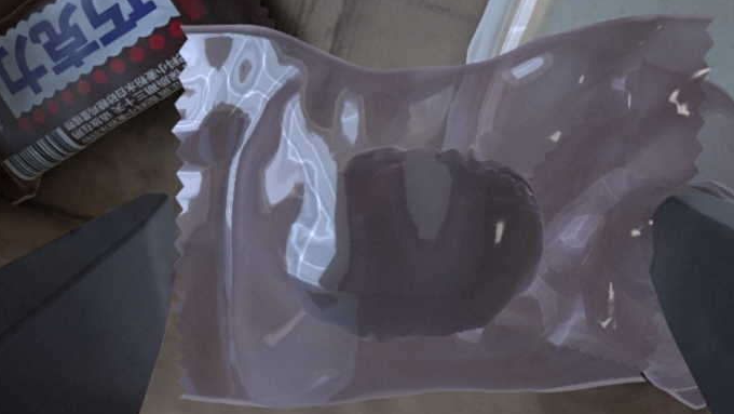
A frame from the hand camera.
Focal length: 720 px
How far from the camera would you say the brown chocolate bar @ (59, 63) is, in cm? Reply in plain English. Its depth is about 16cm.
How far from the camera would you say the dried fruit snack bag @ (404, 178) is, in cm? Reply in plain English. Its depth is about 9cm.
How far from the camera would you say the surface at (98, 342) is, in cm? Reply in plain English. Its depth is about 8cm.
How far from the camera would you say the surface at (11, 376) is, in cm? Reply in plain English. Its depth is about 6cm.
